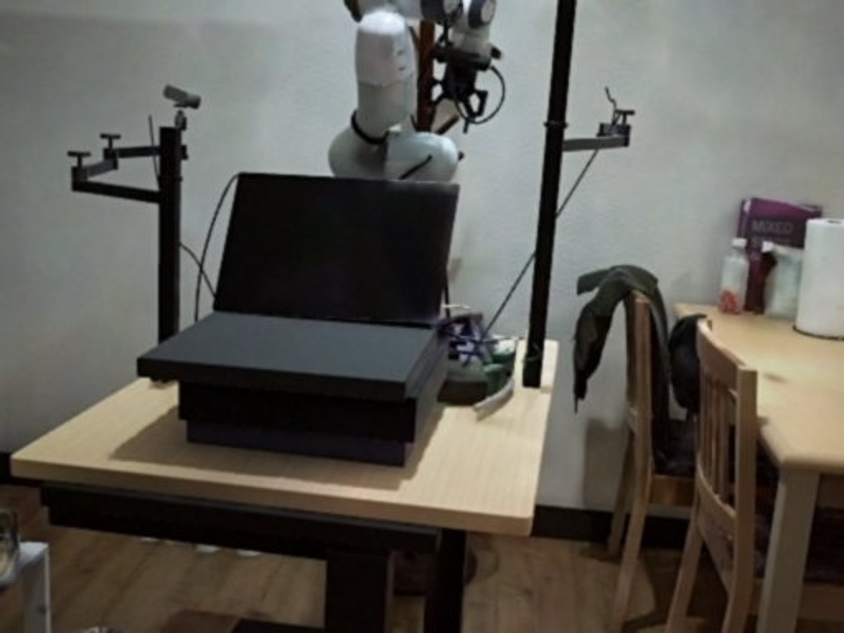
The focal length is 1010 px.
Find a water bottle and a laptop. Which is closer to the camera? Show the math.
Water bottle: at (737, 253), depth: about 277.9 cm
Laptop: at (353, 320), depth: about 159.0 cm
Compare the depths: 159.0 < 277.9
Closer: laptop
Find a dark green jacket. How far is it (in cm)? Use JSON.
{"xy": [589, 335], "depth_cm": 258.1}
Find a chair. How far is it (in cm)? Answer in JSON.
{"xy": [749, 516], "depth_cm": 190.5}
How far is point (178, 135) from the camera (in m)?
1.72
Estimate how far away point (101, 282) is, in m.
3.07
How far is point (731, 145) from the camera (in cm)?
283.3
